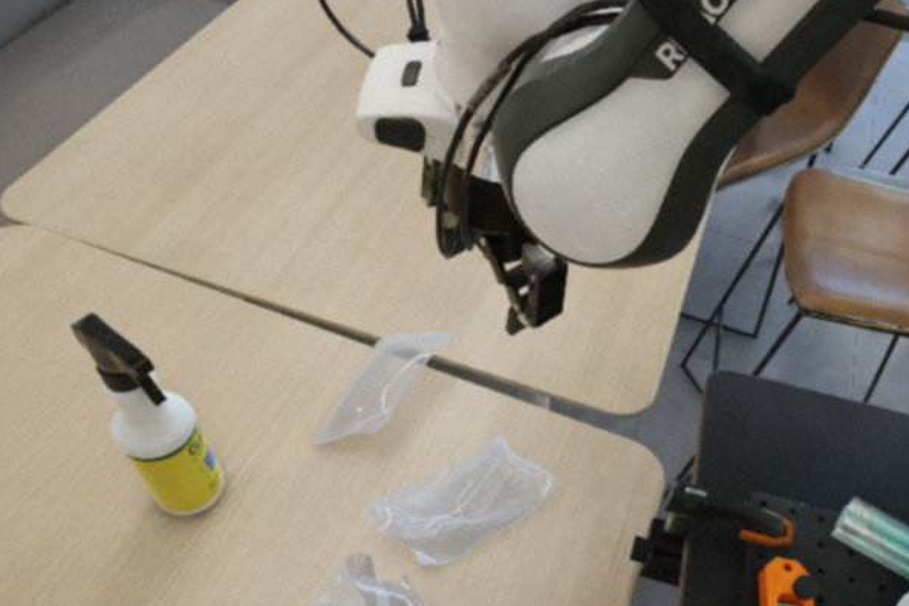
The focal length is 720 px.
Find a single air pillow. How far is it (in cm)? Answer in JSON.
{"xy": [380, 398], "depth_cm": 74.5}
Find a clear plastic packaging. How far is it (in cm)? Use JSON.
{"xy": [439, 508], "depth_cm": 70.6}
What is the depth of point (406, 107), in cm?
41.4
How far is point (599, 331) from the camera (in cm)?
92.5
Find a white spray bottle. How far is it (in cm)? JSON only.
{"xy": [164, 459], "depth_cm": 64.5}
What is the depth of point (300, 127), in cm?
111.0
